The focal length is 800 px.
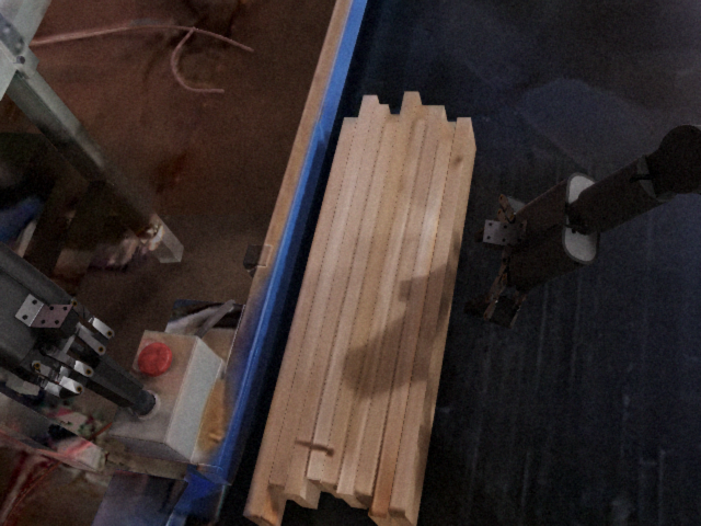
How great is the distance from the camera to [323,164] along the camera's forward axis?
1138mm

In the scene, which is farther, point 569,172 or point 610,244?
point 569,172

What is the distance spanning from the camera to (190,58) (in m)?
2.681

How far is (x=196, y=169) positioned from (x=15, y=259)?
171.0 centimetres

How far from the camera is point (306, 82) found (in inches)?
98.37

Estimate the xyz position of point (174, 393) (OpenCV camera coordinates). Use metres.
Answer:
(-0.190, 0.141, 0.866)

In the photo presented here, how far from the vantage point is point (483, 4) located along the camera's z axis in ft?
3.984

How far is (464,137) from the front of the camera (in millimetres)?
1017

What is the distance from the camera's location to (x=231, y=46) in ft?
8.729

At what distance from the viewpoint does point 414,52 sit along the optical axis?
3.941ft

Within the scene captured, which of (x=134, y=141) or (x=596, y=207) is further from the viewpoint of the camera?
(x=134, y=141)

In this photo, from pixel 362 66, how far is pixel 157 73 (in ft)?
5.406

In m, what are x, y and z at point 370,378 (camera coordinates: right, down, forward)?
(0.022, 0.128, 0.888)

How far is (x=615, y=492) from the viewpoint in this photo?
83.3 centimetres

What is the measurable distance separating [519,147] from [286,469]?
20.58 inches

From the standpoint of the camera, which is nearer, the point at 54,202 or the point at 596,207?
the point at 596,207

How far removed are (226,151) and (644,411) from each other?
5.874 feet
